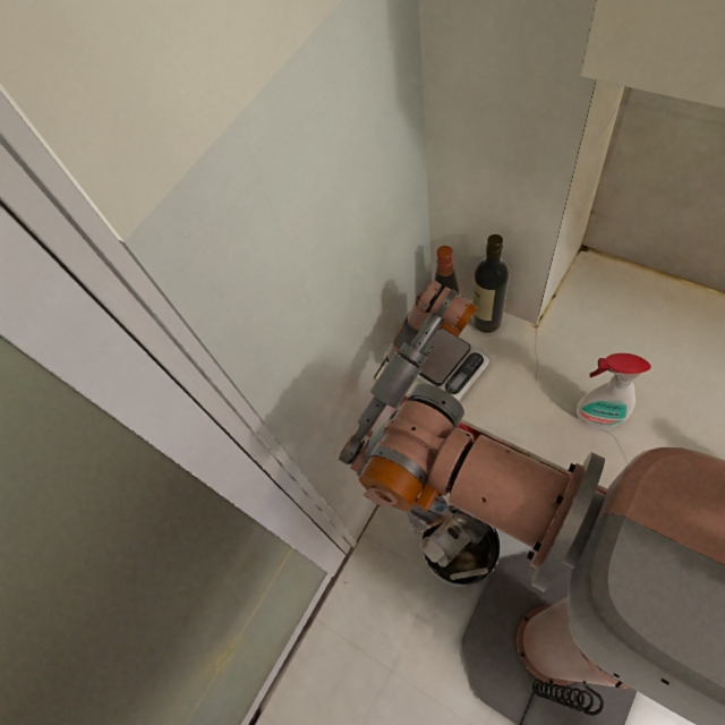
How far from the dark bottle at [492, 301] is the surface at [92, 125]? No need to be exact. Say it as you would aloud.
Ninety-one centimetres.
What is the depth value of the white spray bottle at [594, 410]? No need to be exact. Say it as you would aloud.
One hundred fourteen centimetres.
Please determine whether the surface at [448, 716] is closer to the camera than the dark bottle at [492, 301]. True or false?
False.
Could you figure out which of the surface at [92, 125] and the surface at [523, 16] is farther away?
The surface at [523, 16].
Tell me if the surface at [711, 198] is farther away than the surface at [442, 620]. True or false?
False.
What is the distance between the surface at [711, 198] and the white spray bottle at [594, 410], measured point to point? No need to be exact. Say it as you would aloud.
Forty-eight centimetres.
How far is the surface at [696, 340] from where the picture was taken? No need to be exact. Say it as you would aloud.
One hundred twenty-six centimetres.
